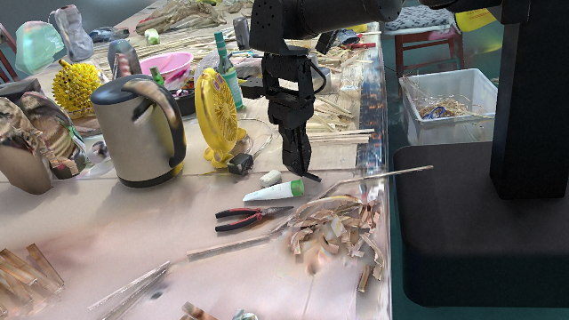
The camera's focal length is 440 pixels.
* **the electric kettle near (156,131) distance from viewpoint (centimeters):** 102
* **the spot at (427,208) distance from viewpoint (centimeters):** 136
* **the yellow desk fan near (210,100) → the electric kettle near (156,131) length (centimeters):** 14
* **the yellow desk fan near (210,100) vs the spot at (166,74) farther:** spot at (166,74)
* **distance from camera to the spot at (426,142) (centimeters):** 201
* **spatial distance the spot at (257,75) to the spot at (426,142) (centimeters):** 90
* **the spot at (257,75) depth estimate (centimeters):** 154
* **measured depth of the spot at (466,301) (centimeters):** 129
